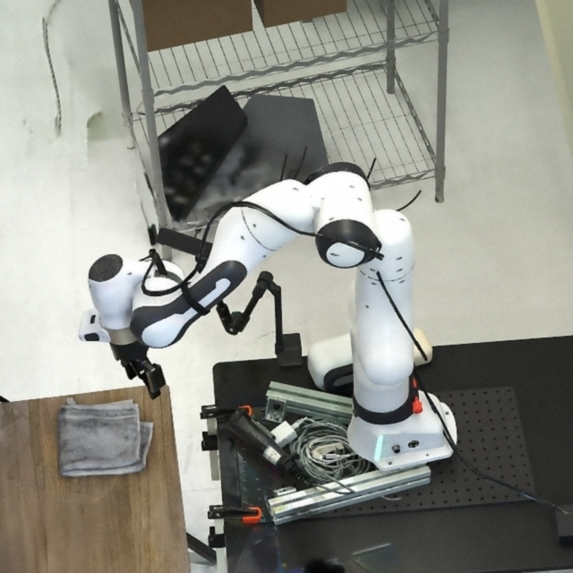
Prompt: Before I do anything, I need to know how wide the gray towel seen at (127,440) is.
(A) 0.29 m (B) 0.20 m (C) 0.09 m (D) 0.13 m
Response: (B) 0.20 m

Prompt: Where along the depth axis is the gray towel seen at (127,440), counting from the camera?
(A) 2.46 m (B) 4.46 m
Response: (B) 4.46 m

